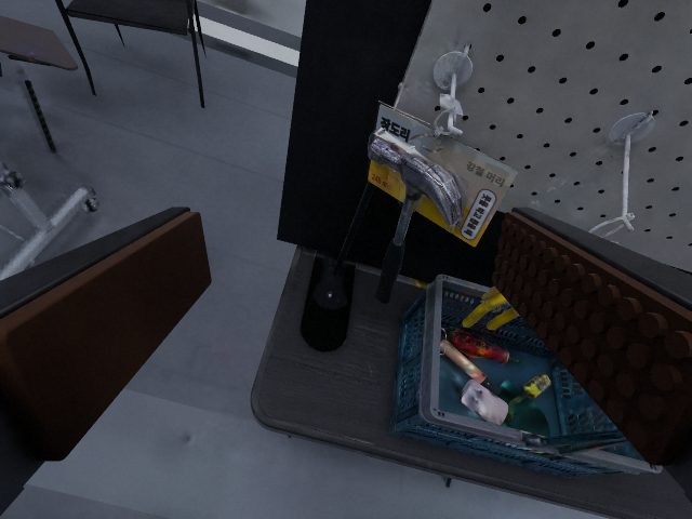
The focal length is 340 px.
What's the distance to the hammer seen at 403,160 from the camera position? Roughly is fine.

About 31 centimeters from the camera.

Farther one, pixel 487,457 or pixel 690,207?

Pixel 487,457 is the more distant one.

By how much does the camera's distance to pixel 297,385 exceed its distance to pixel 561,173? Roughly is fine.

The gap is 16 centimeters.

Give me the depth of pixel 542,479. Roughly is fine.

The depth is 52 centimeters.

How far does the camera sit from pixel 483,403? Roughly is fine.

I'd say 52 centimeters.

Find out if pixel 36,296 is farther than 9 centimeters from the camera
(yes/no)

No

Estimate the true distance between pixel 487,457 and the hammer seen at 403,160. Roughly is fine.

approx 47 centimeters

